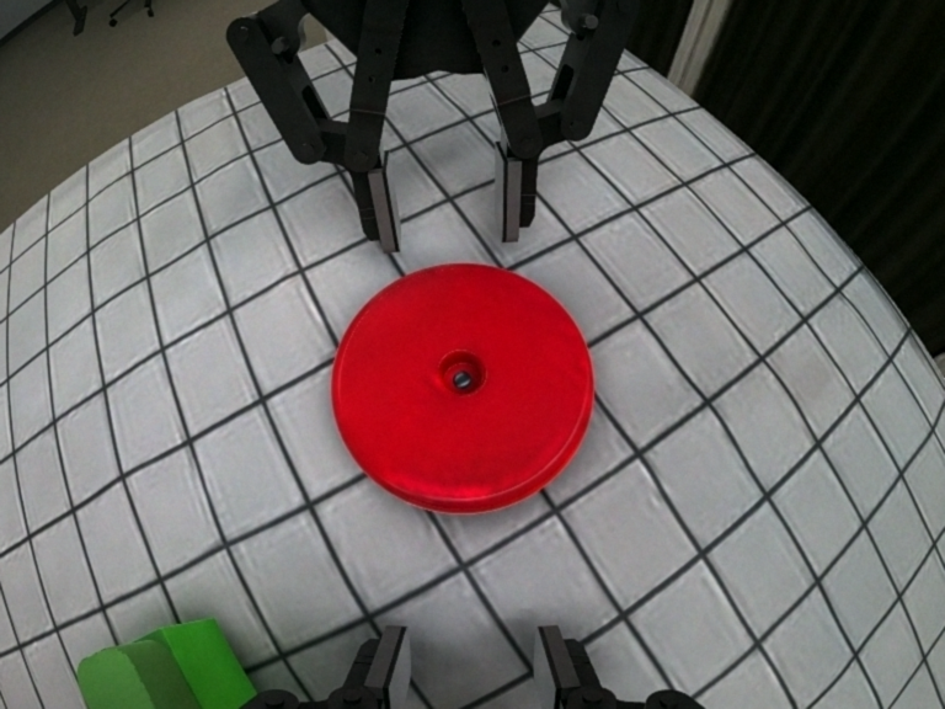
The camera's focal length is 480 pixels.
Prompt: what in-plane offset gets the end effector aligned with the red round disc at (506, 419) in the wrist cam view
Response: Adjust 1.2 centimetres right and 7.6 centimetres up.

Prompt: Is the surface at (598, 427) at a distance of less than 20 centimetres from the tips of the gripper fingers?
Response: Yes.

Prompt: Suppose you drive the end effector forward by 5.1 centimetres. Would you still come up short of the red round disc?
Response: No.

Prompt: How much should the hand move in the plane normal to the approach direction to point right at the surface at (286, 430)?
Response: In the gripper frame, pointing the fingers straight at the surface at (286, 430) calls for a shift of 7.3 centimetres left and 6.9 centimetres up.

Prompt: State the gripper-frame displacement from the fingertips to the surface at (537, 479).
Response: Move 2.2 centimetres right, 5.6 centimetres up and 2.3 centimetres forward.

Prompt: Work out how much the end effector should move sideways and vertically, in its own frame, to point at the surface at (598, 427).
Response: The sideways and vertical offset from the gripper's axis to the surface at (598, 427) is 4.8 centimetres right and 7.0 centimetres up.

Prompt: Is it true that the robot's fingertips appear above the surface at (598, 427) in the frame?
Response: No.

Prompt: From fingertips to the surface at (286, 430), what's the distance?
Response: Approximately 10.9 centimetres.

